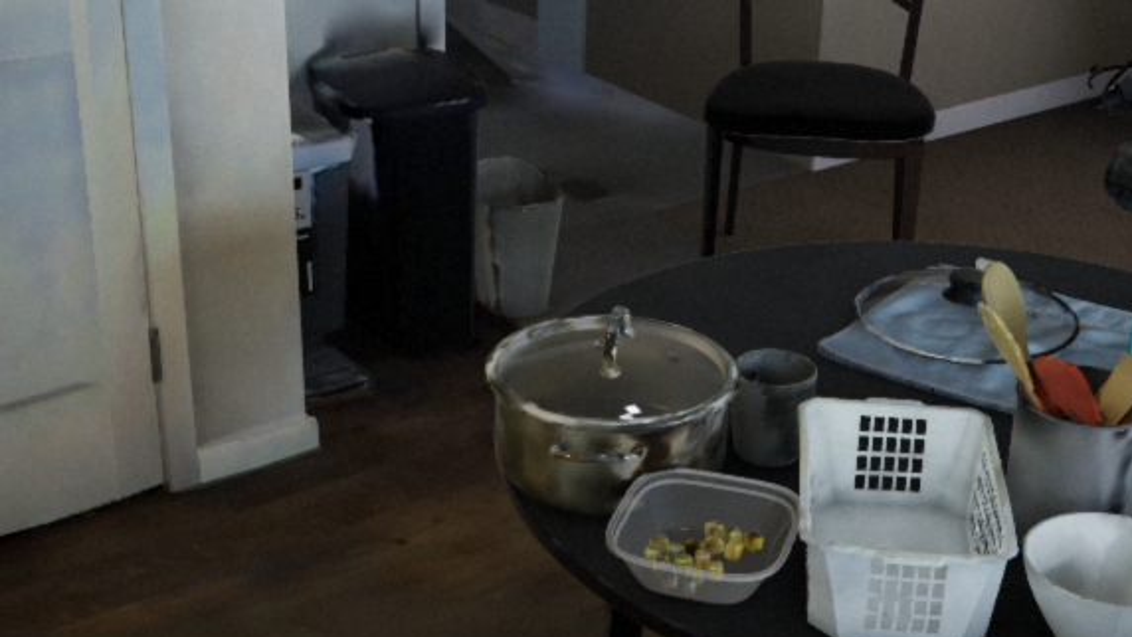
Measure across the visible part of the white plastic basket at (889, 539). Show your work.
Actual span ≈ 19.2 cm
Edges: (799, 525), (1013, 522)
Apparent span = √((1013 - 799)² + (525 - 522)²) = 214 px
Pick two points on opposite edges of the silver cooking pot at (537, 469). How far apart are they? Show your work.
Actual span ≈ 23.5 cm
Edges: (496, 453), (726, 437)
Apparent span = √((726 - 496)² + (453 - 437)²) = 231 px
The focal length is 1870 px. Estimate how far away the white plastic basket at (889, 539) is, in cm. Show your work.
Depth = focal length · actual span / apparent span = 1870 · 19.2 / 214 = 167.8 cm
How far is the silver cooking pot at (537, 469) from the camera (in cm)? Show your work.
Depth = focal length · actual span / apparent span = 1870 · 23.5 / 231 = 190.2 cm
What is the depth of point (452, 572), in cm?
316.0
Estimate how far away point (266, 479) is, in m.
3.420
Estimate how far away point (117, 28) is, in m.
2.987
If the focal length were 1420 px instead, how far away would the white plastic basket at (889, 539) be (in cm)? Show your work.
Depth = focal length · actual span / apparent span = 1420 · 19.2 / 214 = 127.4 cm
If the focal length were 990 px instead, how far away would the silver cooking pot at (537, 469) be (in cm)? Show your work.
Depth = focal length · actual span / apparent span = 990 · 23.5 / 231 = 100.7 cm
